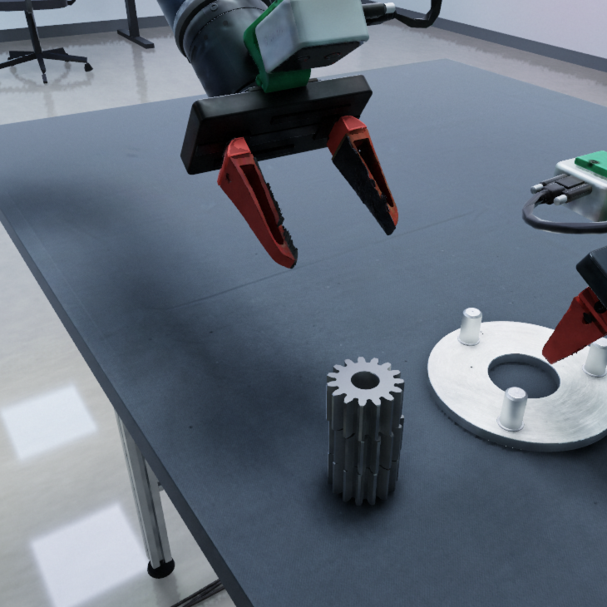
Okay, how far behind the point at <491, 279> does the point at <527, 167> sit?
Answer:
The point at <527, 167> sits 23.0 centimetres further back.
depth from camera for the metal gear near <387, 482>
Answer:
That's 37.9 centimetres.
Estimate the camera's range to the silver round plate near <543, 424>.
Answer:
Its depth is about 42.7 centimetres.
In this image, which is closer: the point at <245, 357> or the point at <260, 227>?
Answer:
Looks like the point at <260, 227>.
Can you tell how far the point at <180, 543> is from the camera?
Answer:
Its depth is about 143.4 centimetres.
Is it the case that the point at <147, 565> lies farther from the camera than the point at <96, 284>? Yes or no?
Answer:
yes
